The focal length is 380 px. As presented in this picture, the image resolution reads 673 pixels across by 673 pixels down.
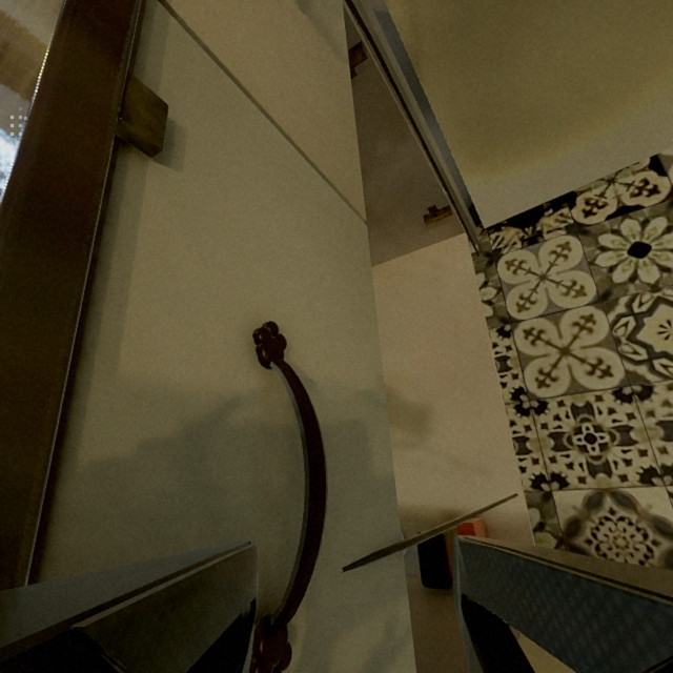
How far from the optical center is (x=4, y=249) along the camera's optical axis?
0.284ft

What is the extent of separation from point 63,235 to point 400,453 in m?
0.93

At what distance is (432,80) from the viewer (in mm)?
620

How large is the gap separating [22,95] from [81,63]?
0.02 meters

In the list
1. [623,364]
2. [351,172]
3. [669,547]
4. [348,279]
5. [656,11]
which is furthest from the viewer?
[623,364]

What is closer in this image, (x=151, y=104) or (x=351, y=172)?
(x=151, y=104)

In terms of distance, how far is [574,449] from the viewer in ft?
2.75

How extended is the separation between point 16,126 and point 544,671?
53.8 cm

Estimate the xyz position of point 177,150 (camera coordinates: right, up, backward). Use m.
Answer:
(-0.064, 0.075, -0.154)

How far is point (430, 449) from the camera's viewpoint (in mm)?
902

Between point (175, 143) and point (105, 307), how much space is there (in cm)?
8.1

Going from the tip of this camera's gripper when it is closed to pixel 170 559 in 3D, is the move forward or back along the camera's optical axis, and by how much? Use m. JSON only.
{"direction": "back", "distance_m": 0.027}

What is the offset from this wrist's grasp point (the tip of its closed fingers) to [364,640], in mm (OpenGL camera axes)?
(9, -94, -103)

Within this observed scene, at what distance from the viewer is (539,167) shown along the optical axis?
827 mm

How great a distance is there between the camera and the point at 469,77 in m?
0.62

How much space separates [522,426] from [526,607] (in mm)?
971

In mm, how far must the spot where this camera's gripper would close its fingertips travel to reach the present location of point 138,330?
95

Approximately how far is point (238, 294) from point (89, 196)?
6.7cm

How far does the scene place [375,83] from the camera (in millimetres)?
614

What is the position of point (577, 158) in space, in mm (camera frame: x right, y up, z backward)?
(516, 381, -815)

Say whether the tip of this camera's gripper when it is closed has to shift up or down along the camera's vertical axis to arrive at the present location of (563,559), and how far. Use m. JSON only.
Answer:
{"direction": "up", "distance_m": 0.022}

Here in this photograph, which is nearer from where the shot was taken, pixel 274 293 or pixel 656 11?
pixel 274 293

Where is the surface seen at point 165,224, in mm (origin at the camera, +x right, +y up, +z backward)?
(-63, 41, -140)

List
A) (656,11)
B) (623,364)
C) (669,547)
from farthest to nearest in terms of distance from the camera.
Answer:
(623,364) > (669,547) > (656,11)

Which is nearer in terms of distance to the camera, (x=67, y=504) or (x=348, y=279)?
(x=67, y=504)

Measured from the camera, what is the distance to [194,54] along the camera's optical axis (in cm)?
17.9

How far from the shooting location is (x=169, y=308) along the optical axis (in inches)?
5.22
